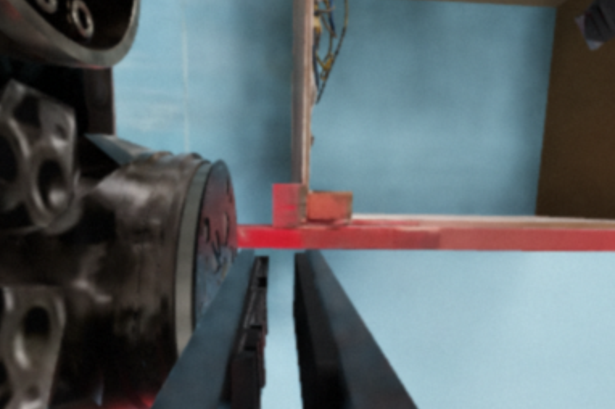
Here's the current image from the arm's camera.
Depth of pixel (111, 218) from the viewer (centimetres)? Reply in plain English. 9.8 centimeters, roughly.
Depth of the round metal machine component at (184, 319) from the viewer (centimetres)? Reply in plain English. 10.2 centimeters, roughly.
Depth of pixel (61, 132) from the viewer (centimetres)? Reply in plain English. 9.8 centimeters, roughly.
Depth of pixel (195, 277) from the viewer (centimetres)? Reply in plain English. 10.2 centimeters, roughly.
